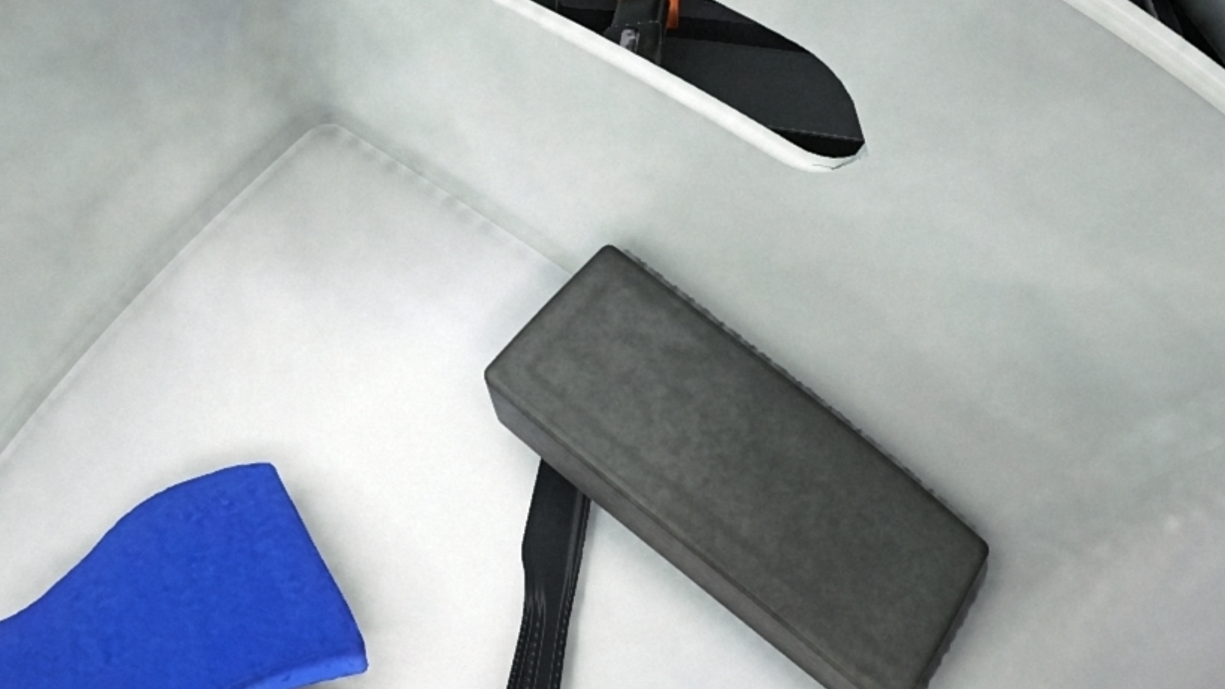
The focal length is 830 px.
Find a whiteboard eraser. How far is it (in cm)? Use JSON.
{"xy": [850, 592], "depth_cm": 18.5}
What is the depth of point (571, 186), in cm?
20.9
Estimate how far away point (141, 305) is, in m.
0.25
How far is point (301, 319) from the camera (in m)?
0.24
